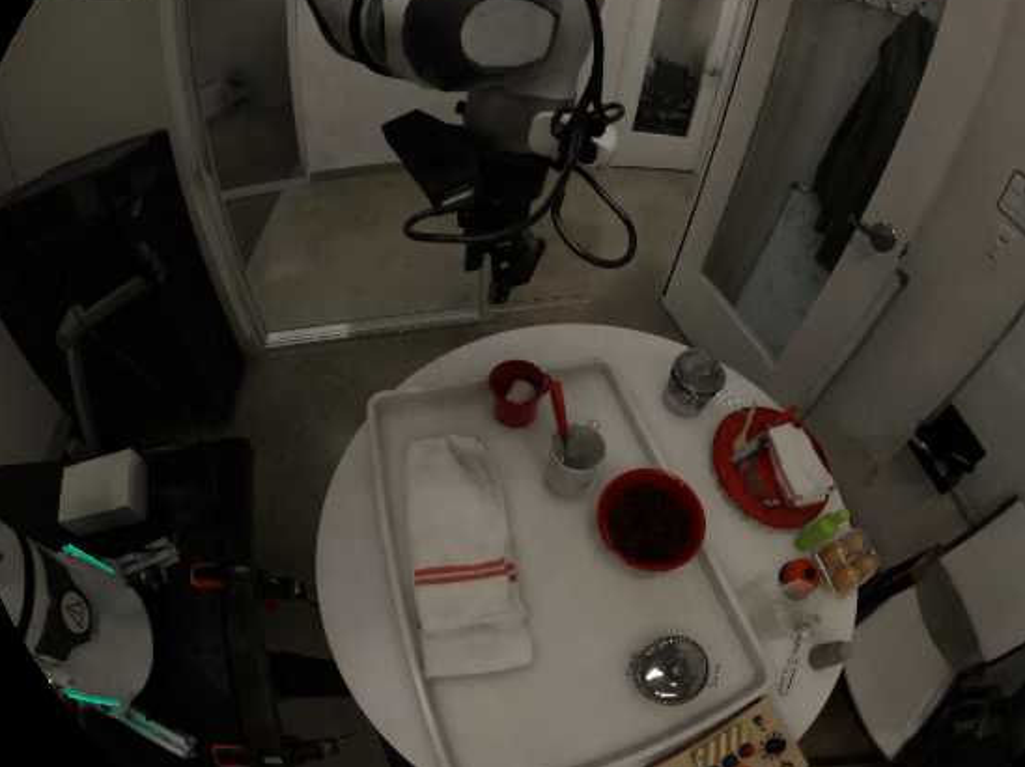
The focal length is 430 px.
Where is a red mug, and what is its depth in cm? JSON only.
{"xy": [518, 370], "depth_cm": 71.0}
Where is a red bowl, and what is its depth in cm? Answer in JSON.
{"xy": [615, 488], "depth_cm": 59.2}
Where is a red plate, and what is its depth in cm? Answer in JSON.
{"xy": [734, 486], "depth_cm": 65.3}
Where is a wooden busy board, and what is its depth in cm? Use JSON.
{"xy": [764, 753], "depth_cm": 32.3}
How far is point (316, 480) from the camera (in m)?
1.251
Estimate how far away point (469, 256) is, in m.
0.455
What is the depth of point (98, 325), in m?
0.849
